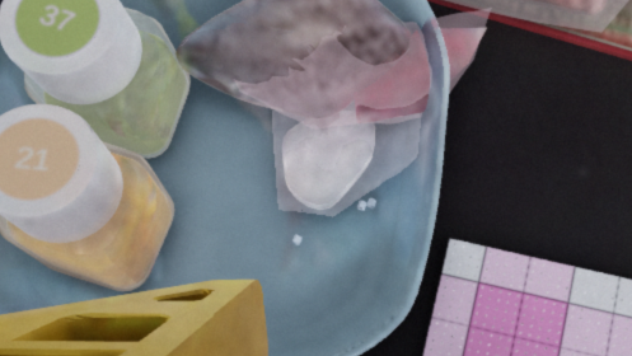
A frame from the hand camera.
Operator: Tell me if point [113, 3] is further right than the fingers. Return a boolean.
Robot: False
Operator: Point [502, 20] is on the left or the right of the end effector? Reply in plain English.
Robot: Measured against the claw, point [502, 20] lies right.
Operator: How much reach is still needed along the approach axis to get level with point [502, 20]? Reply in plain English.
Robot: The forward distance from the fingertips along the gripper's pointing direction to point [502, 20] is 16.3 centimetres.
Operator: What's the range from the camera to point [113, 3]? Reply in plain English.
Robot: Measured from the camera, point [113, 3] is 17.1 centimetres away.
